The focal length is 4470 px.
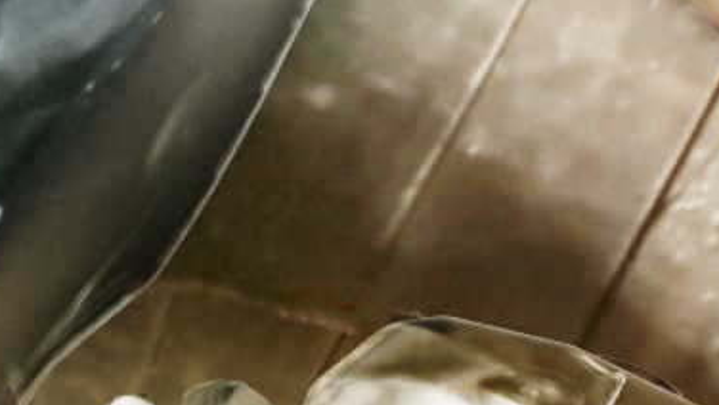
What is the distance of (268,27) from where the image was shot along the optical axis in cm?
222.9

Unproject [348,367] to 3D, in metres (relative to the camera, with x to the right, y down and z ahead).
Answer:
(-0.005, 0.071, 1.925)

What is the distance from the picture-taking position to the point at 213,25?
83.11 inches

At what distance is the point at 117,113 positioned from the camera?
6.687 feet

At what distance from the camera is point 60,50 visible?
6.537 feet

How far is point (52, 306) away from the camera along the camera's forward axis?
7.110ft

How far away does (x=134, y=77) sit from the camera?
2.03 meters

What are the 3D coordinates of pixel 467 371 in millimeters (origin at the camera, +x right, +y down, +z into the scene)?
(46, 72, 1910)

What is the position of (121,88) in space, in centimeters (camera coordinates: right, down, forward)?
(-10.8, -5.2, 202.5)

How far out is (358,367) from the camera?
1921 millimetres

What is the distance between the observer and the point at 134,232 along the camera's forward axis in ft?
7.17

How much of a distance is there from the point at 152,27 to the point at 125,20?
0.067 feet

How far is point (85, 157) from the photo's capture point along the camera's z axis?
2036 mm
